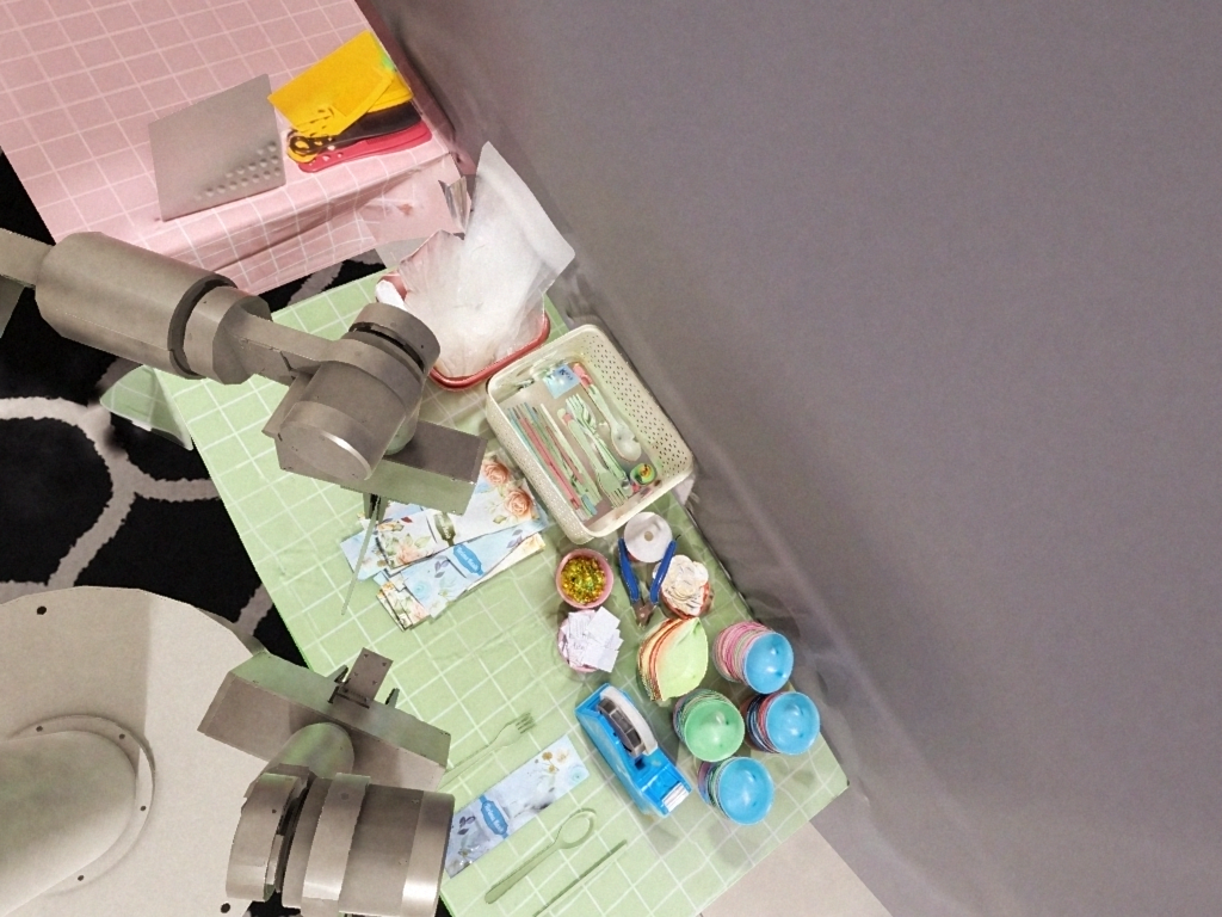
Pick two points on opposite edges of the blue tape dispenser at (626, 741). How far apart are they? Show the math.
Physical size ≈ 17.2 cm
Opposite edges: (593, 692), (672, 809)
Size in pixels = √((672 − 593)² + (809 − 692)²) = 141 px
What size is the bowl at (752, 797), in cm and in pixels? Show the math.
Physical size ≈ 7.2 cm
Opposite edges: (717, 791), (774, 791)
Size in pixels = 774 − 717 = 57 px
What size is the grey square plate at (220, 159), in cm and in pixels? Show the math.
Physical size ≈ 17.4 cm
Opposite edges: (154, 168), (277, 132)
Size in pixels = √((277 − 154)² + (168 − 132)²) = 128 px
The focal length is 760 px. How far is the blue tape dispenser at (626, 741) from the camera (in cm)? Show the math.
Distance from the camera = focal length × physical size ÷ size in pixels = 760 × 17.2 ÷ 141 = 92.7 cm
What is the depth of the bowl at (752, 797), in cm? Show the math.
Distance from the camera = focal length × physical size ÷ size in pixels = 760 × 7.2 ÷ 57 = 96.0 cm
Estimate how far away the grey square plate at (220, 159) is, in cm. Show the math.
Distance from the camera = focal length × physical size ÷ size in pixels = 760 × 17.4 ÷ 128 = 103.3 cm
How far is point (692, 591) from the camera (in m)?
1.07
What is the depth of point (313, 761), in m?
0.44
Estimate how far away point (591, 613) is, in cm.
102.9
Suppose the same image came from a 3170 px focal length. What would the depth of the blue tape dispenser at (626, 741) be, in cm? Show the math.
Distance from the camera = focal length × physical size ÷ size in pixels = 3170 × 17.2 ÷ 141 = 386.7 cm
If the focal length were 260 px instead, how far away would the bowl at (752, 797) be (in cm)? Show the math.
Distance from the camera = focal length × physical size ÷ size in pixels = 260 × 7.2 ÷ 57 = 32.8 cm
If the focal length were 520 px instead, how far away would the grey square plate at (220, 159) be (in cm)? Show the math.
Distance from the camera = focal length × physical size ÷ size in pixels = 520 × 17.4 ÷ 128 = 70.7 cm
